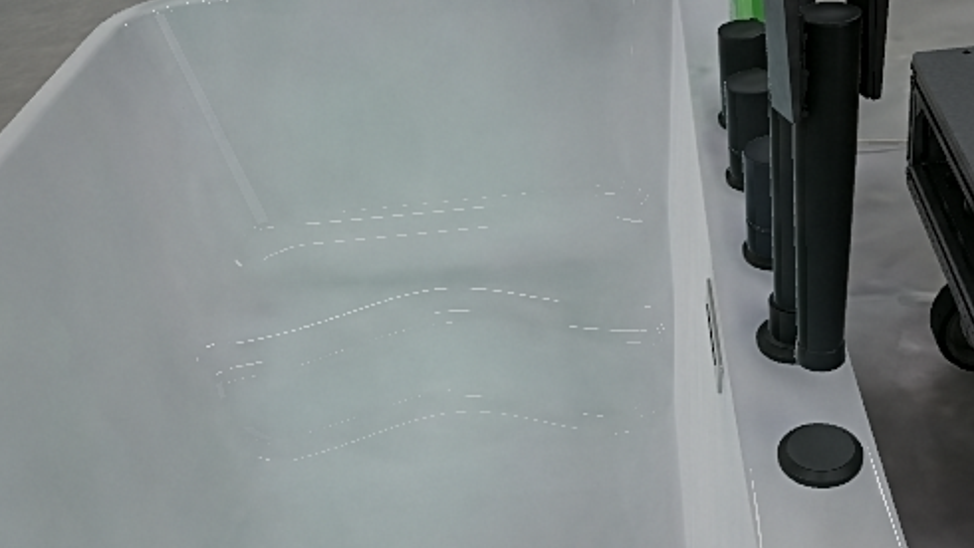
### Planning a pinch grasp on the hand shower: how wide is it? Answer in cm. Return JSON.
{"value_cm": 2.7}

### Tell me how far into the scene the hand shower sits, measured from the camera. Answer in cm. Return JSON.
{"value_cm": 47.5}

